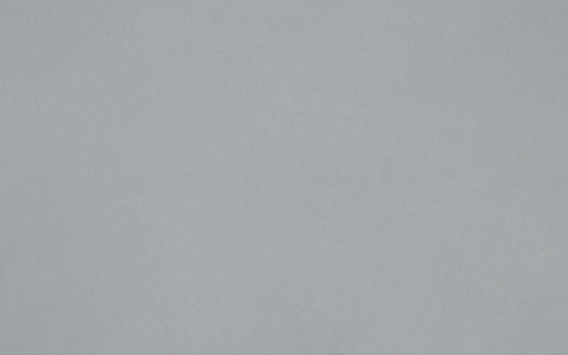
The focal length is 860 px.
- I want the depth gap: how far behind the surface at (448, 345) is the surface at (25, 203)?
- Approximately 4.4 cm.
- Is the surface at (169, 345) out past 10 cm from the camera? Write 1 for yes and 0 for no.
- 1
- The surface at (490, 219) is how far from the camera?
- Approximately 24.5 cm.
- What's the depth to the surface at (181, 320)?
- Approximately 23.1 cm.
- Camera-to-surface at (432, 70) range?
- Approximately 28.7 cm.
